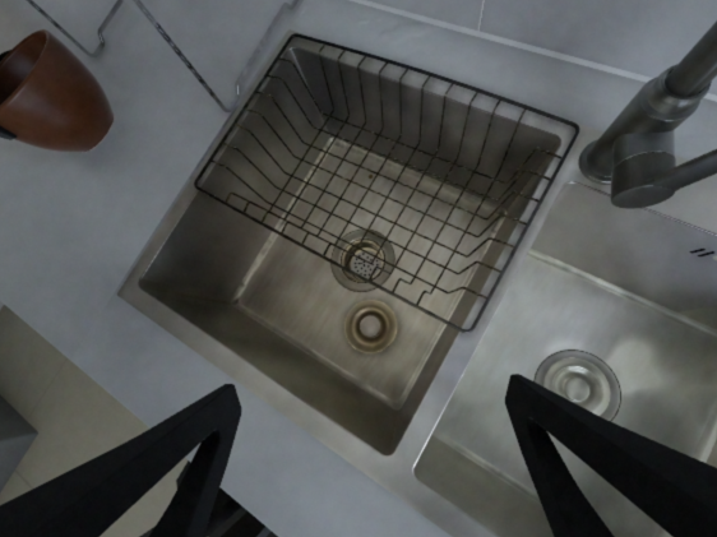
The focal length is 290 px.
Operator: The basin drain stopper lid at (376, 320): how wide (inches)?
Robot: Close to 3.5 in.
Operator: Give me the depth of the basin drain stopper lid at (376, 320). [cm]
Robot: Roughly 46.4 cm.
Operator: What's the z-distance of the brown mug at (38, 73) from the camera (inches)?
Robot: 9.6 in or so.
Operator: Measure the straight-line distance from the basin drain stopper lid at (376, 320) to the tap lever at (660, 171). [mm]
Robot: It comes to 354 mm.
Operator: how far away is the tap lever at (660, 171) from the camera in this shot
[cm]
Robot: It's 22.2 cm away.
